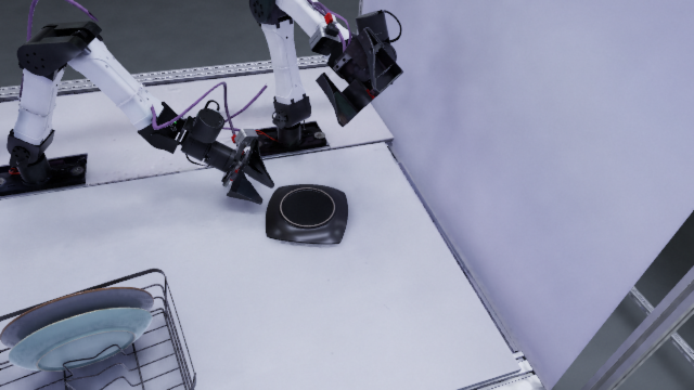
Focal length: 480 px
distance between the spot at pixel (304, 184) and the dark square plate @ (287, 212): 11 centimeters
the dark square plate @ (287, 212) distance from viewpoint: 110 centimeters
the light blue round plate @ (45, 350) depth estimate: 68 centimeters
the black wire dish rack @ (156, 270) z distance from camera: 85 centimeters
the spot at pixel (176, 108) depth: 140 centimeters
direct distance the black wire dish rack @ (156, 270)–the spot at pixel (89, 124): 68 centimeters
